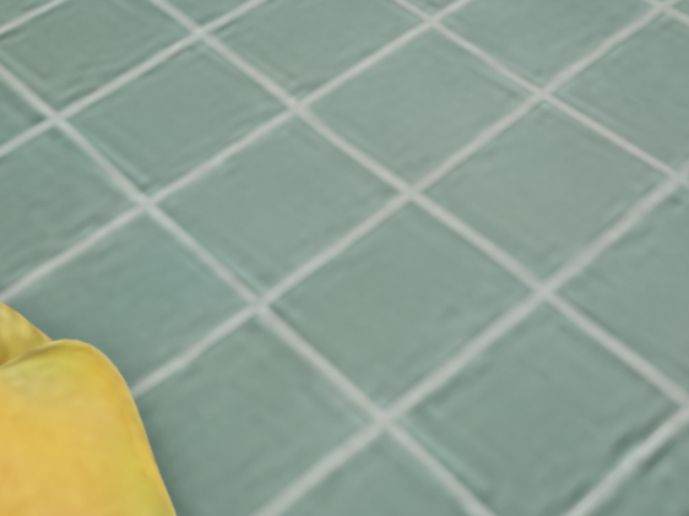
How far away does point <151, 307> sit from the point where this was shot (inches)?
About 8.9 inches

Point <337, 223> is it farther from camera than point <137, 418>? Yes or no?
Yes

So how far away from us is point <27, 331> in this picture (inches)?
About 7.9 inches

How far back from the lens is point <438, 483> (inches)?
About 8.0 inches

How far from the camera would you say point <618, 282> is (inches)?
About 9.2 inches

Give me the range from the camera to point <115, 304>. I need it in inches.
About 8.9 inches

